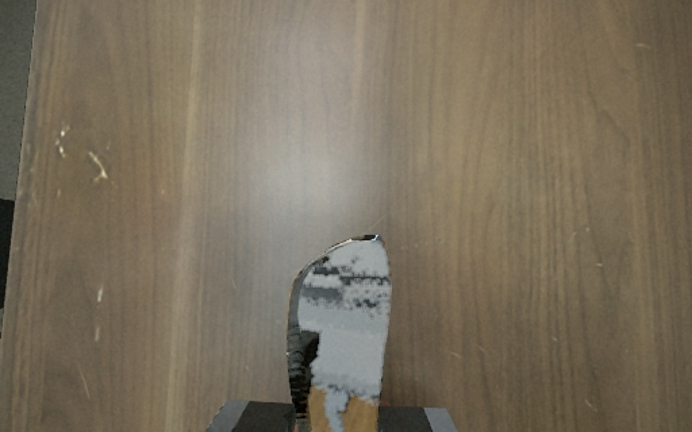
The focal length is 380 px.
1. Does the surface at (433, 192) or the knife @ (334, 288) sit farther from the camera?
surface at (433, 192)
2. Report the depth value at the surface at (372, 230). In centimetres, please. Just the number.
23.5
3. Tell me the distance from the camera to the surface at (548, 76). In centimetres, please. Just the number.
24.0
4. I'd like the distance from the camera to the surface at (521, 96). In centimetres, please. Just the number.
24.0
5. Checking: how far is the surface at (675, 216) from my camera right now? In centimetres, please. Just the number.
23.1
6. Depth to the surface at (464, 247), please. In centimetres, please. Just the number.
23.3
